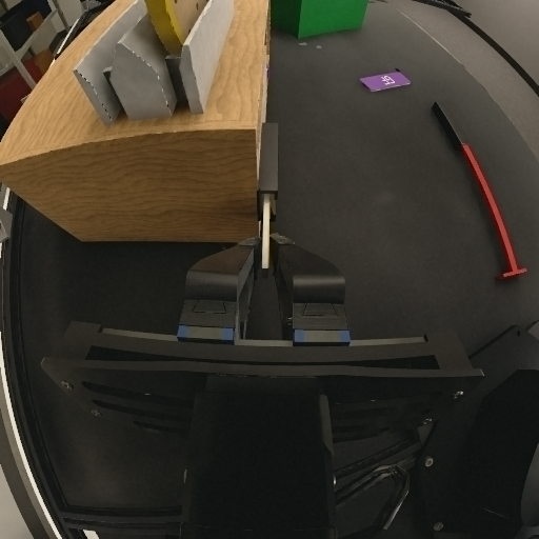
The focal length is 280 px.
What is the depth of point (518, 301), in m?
0.21
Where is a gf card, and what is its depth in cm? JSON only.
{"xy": [373, 84], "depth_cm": 28.5}
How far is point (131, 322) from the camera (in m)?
0.20
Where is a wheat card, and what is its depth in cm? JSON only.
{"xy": [264, 242], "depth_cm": 14.6}
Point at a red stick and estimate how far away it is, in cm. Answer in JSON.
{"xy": [453, 134], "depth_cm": 25.7}
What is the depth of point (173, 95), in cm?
10.0
